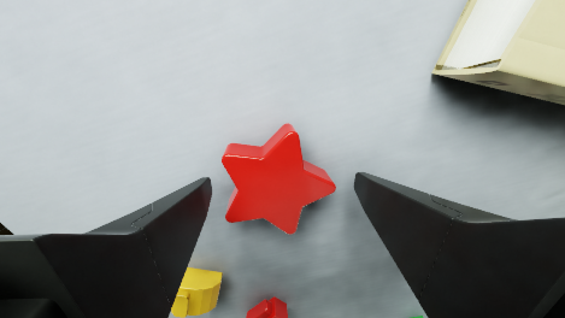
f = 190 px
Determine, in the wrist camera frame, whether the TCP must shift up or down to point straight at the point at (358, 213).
Down.
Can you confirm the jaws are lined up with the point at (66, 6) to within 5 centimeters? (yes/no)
No.
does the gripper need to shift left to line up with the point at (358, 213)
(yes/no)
No.
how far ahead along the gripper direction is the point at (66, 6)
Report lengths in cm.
1.1 centimeters.
